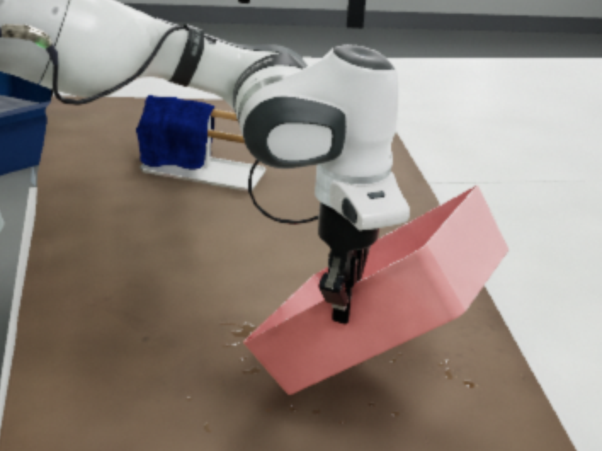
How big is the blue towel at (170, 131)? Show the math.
Real size ≈ 15.0 cm
Endpoints: (136, 129), (207, 135)
Size in pixels = sqrt((207 - 136)^2 + (135 - 129)^2) = 71 px
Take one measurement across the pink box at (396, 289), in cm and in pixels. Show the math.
Real size ≈ 37.3 cm
Endpoints: (262, 364), (501, 232)
Size in pixels = sqrt((501 - 262)^2 + (364 - 232)^2) = 273 px
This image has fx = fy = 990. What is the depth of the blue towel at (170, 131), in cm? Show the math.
Depth = focal length * real size / size in pixels = 990 * 15.0 / 71 = 209.2 cm
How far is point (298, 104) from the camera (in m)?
1.06
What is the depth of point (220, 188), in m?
2.00
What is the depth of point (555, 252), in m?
1.89
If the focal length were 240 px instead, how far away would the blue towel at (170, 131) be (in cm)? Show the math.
Depth = focal length * real size / size in pixels = 240 * 15.0 / 71 = 50.7 cm
